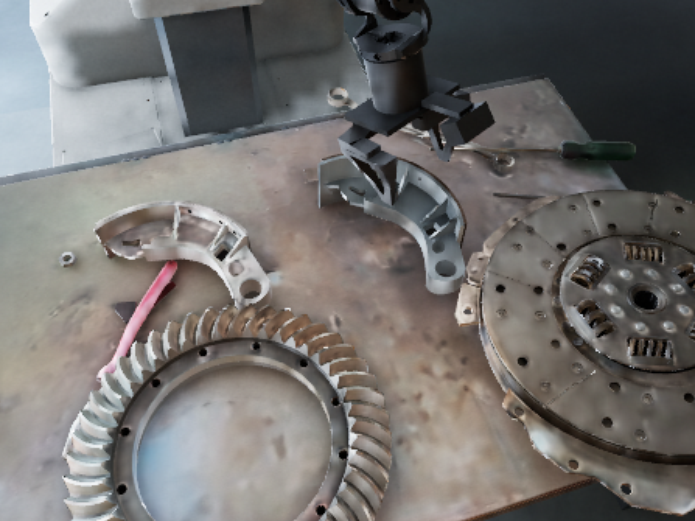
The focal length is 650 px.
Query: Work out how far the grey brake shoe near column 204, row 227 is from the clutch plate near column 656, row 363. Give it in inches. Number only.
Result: 18.4
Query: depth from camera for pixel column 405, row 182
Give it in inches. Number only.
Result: 28.4
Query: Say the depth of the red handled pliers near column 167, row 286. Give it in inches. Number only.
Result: 27.4
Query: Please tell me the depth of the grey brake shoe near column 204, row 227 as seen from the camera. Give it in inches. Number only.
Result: 27.7
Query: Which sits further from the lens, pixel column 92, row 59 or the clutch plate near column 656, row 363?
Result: pixel column 92, row 59
